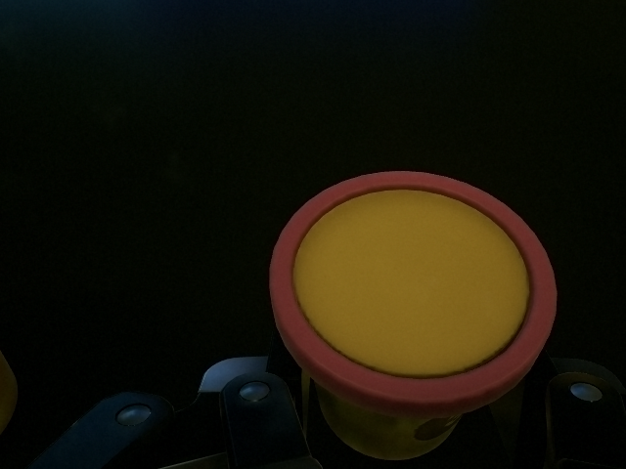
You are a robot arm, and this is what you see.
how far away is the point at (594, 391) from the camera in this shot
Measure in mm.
97 mm.
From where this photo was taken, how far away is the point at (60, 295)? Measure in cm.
20.9 cm.
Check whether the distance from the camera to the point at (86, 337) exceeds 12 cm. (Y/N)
Y.
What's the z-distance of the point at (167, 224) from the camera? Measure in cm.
23.0 cm.
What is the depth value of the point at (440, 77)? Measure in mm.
294 mm.
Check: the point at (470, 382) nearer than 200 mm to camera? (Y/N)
Y.
